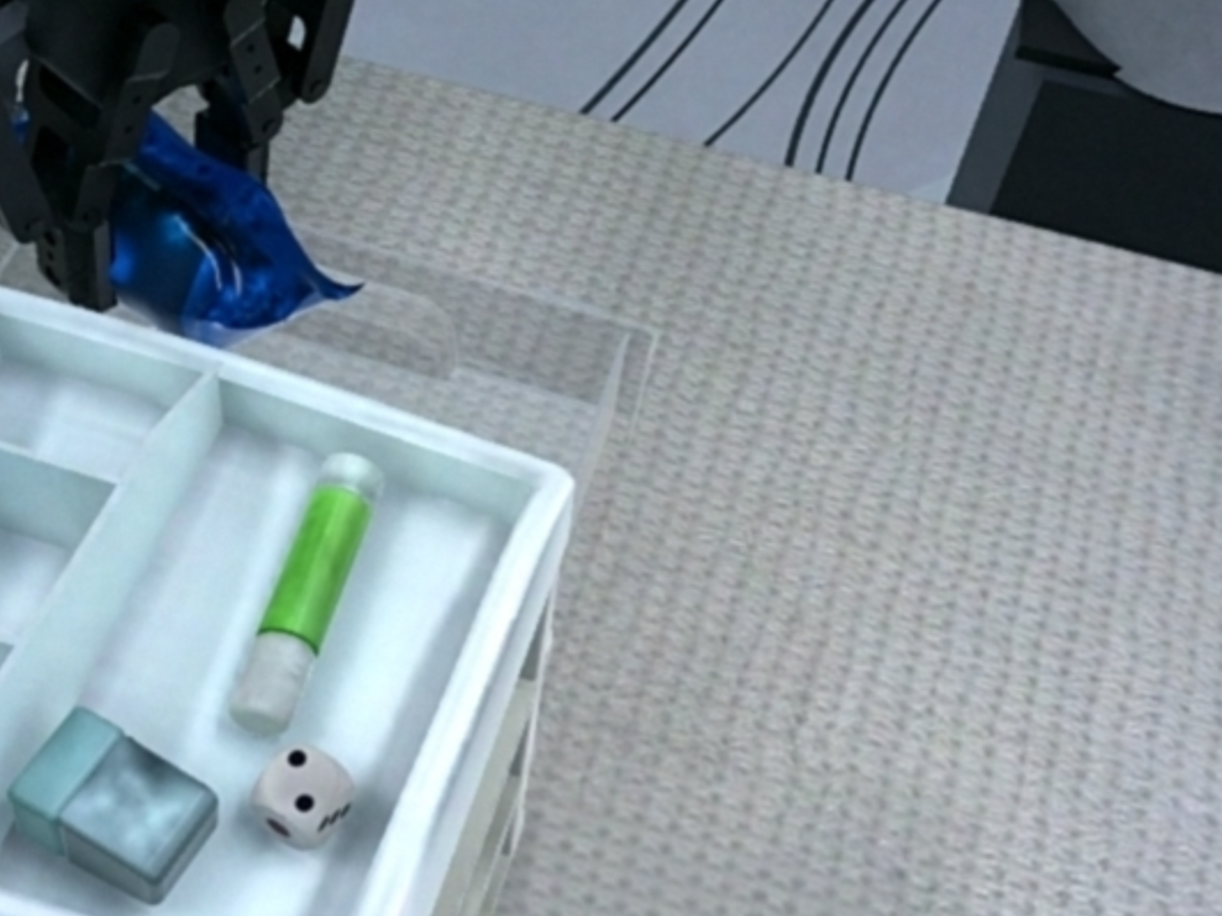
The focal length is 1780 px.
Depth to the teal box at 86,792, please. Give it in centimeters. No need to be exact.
The camera is 36 centimeters from the teal box at 86,792.
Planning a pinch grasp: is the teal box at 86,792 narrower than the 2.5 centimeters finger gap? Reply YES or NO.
NO
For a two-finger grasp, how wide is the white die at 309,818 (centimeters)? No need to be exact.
Around 2 centimeters, I'd say.
